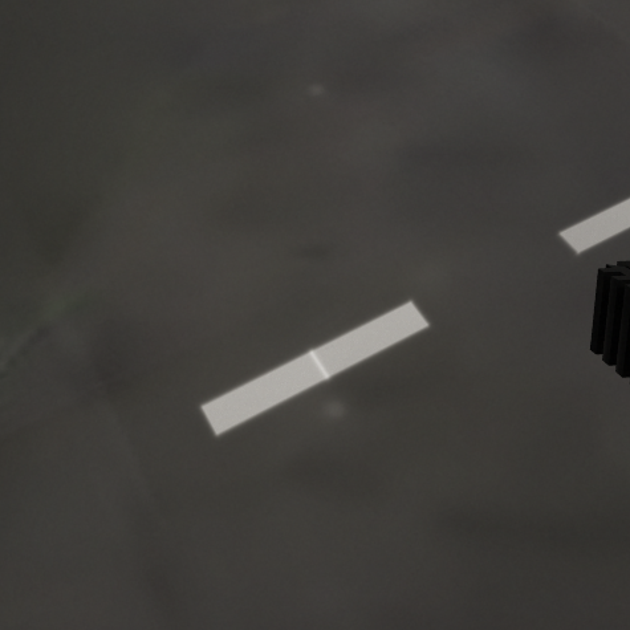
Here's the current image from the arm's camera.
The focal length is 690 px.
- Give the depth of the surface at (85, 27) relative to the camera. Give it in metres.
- about 0.965 m
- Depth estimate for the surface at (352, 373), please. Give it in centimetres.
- about 70.5 cm
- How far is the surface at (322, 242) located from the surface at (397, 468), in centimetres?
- about 27.3 cm
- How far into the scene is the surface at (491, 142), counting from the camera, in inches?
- about 34.5 in
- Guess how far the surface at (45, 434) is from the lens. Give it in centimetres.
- about 65.9 cm
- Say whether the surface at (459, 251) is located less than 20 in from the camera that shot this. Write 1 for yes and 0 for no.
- 0
